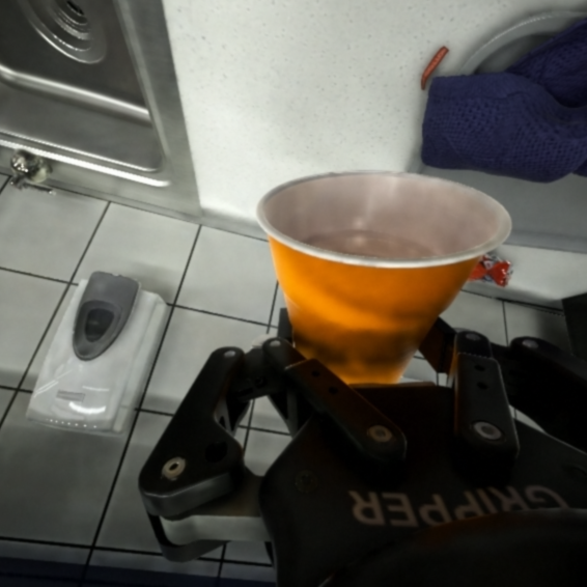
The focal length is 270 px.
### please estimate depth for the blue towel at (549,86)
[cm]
Close to 27.1 cm.

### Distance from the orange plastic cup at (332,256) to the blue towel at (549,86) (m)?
~0.365 m

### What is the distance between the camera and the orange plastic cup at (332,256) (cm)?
I'd say 7.5 cm.

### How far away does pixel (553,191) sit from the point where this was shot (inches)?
It's 15.4 in away.

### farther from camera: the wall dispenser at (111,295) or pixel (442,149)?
It would be the wall dispenser at (111,295).

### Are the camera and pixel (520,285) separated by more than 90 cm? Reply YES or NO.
NO

